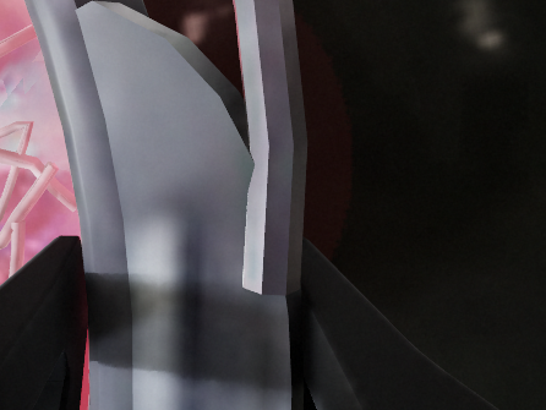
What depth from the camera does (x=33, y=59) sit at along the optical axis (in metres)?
0.11

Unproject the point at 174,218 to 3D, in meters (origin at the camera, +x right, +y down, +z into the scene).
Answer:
(-0.010, 0.001, 0.071)

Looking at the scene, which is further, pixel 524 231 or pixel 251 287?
pixel 524 231

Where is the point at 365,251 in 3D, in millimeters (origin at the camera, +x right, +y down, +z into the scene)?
(24, 12, 192)

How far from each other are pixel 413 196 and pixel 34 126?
0.344ft

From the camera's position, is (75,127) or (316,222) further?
(316,222)

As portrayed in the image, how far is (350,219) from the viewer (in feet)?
0.63

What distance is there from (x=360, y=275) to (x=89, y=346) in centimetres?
12.3

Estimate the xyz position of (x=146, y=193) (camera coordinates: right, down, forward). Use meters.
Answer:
(-0.013, -0.001, 0.072)

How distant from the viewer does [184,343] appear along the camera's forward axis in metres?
0.07

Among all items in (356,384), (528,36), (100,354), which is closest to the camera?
(356,384)

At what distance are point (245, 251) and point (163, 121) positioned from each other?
0.050ft

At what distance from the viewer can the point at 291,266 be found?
6.8cm

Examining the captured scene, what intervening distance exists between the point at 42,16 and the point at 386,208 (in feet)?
0.43

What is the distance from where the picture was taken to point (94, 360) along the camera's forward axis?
78mm

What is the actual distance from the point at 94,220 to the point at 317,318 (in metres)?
0.03

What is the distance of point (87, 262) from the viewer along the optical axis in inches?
2.99

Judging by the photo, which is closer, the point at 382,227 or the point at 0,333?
the point at 0,333

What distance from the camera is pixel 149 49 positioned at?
69 millimetres

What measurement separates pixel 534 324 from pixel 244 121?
13.6 centimetres

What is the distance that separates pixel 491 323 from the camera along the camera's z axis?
0.610ft

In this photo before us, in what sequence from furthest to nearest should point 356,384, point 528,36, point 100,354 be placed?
point 528,36 → point 100,354 → point 356,384

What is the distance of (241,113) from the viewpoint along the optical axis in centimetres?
7.1
